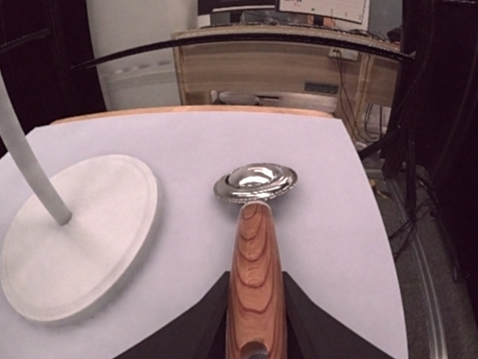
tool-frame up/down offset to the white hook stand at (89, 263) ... 19 mm down.
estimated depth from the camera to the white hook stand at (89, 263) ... 128 mm.
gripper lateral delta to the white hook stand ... 124 mm to the left.
